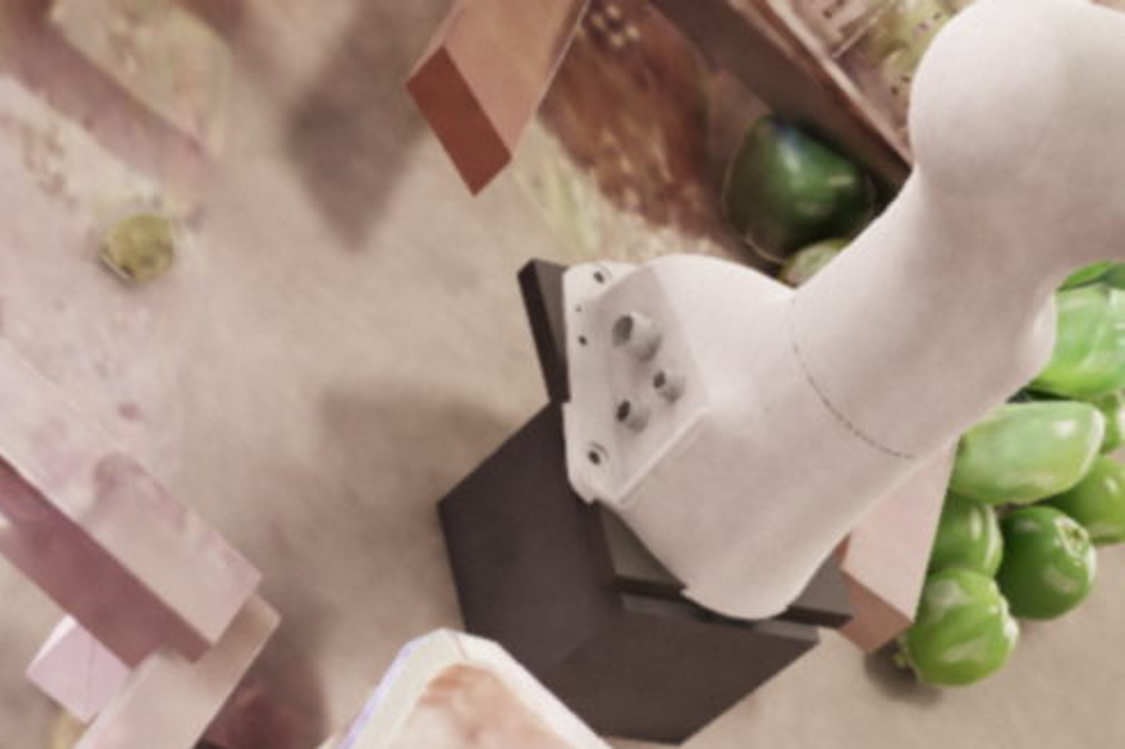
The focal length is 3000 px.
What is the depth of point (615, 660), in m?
1.61
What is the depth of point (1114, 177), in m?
1.34
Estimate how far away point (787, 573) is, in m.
1.58
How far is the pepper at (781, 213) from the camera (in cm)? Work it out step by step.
Real size ≈ 8.1 cm
Endpoints: (758, 251), (824, 148)
Size in the image = √((824 - 758)² + (251 - 148)²) = 122 px
Distance from the camera = focal length · real size / size in the image = 3000 · 8.1 / 122 = 199.2 cm
